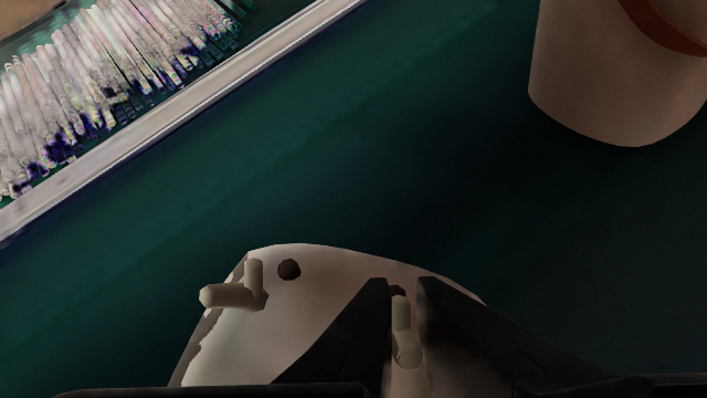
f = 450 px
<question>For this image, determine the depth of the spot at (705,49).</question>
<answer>21.7 cm</answer>
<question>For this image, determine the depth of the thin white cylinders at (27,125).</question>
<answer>42.3 cm</answer>
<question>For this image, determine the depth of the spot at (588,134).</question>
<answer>29.7 cm</answer>
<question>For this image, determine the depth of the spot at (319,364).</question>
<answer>6.4 cm</answer>
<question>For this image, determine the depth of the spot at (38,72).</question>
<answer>47.1 cm</answer>
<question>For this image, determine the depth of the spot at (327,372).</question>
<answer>6.1 cm</answer>
